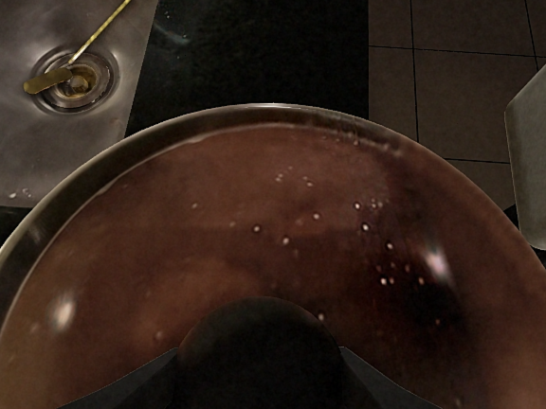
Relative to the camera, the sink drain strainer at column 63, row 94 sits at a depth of 0.513 meters.
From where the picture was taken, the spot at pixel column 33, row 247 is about 0.159 meters away.
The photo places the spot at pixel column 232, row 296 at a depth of 0.132 meters.
